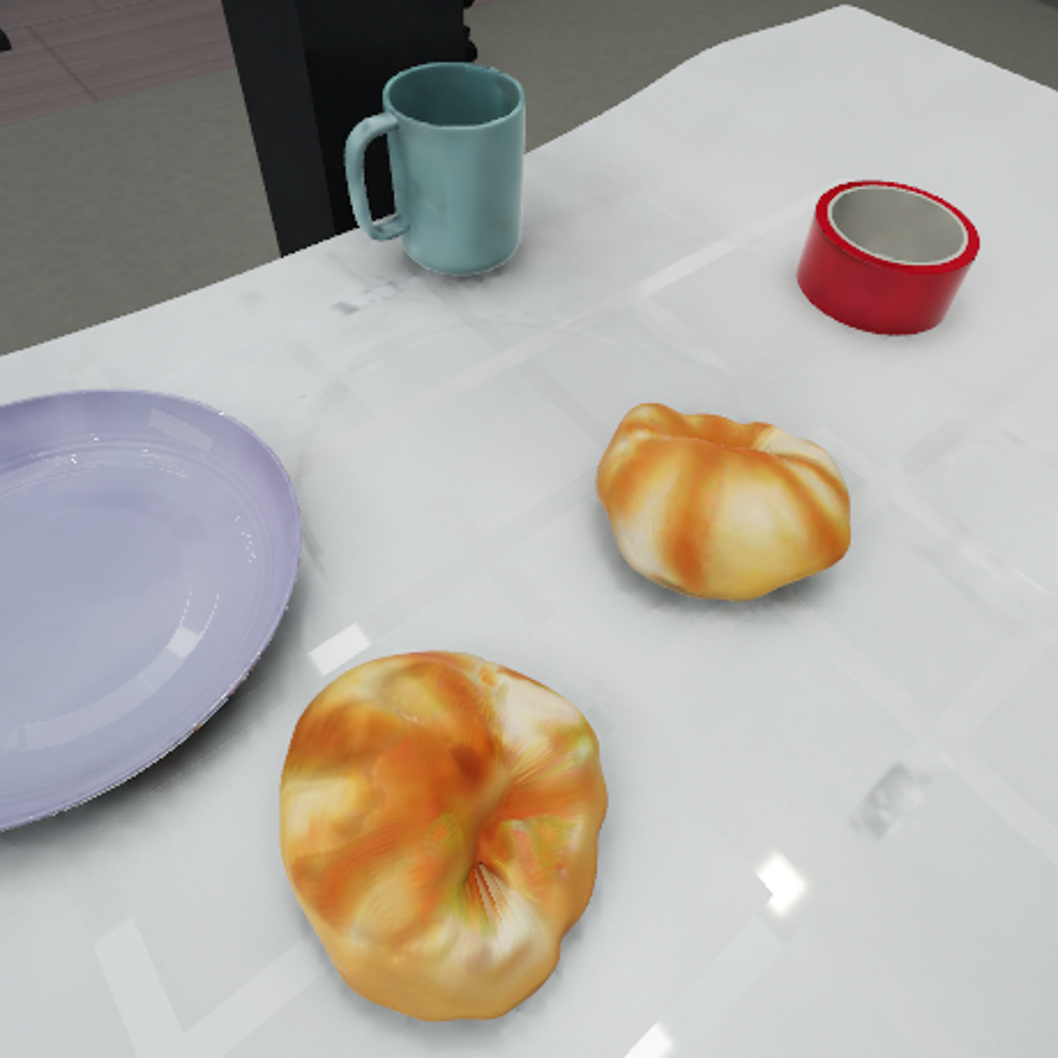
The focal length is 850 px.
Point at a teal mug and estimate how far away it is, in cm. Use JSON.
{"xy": [429, 141], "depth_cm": 43.9}
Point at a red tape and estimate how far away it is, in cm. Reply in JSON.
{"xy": [904, 220], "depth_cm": 53.5}
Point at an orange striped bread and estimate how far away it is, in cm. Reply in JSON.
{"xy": [492, 814], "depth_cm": 27.9}
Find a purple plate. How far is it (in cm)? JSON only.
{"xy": [63, 674], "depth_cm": 32.5}
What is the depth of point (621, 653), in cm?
35.1
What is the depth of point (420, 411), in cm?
43.5
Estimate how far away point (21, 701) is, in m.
0.32
